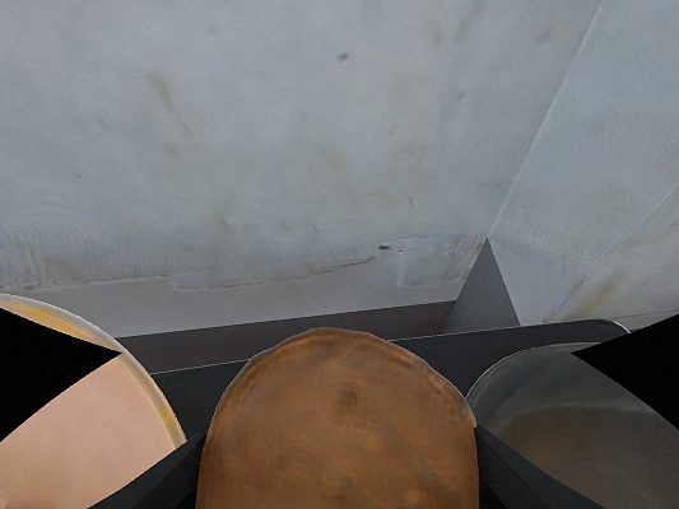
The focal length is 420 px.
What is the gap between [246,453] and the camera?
111mm

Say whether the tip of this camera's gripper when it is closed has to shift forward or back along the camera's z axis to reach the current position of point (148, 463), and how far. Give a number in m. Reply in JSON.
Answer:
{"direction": "forward", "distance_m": 0.095}

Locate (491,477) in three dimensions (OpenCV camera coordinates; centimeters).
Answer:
(3.6, 5.4, 10.0)

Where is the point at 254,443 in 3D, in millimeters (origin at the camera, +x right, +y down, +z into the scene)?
(-23, 50, 111)

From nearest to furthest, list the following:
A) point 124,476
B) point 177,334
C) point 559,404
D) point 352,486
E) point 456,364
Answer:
1. point 352,486
2. point 124,476
3. point 559,404
4. point 456,364
5. point 177,334

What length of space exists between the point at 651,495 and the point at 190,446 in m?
0.25

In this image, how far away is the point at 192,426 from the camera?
0.923ft

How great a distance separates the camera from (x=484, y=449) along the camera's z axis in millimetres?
104

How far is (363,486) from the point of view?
0.355ft

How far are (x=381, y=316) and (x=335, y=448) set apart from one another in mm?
699

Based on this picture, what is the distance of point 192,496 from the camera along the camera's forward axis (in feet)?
0.36

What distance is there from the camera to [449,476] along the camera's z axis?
108 millimetres

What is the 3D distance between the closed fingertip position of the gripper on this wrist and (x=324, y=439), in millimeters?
13

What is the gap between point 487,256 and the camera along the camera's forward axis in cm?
61.6

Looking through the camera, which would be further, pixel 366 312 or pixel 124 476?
pixel 366 312

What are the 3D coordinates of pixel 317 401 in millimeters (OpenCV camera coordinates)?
(-6, 40, 114)

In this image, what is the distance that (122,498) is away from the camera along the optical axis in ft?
0.28

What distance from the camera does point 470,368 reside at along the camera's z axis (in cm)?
30.0

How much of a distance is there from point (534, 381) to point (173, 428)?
0.20m

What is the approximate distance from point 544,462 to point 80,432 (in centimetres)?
26.0

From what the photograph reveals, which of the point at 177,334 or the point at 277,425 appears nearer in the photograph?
the point at 277,425

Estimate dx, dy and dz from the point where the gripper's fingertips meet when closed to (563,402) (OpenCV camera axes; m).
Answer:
(0.137, 0.035, 0.131)

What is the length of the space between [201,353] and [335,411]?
2.640ft

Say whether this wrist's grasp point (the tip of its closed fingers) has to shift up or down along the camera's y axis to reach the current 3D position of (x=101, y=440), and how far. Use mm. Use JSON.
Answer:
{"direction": "down", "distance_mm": 46}

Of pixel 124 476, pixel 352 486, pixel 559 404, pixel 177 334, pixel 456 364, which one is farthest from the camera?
pixel 177 334

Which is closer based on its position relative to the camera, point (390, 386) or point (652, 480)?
point (390, 386)

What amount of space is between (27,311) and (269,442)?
0.535ft
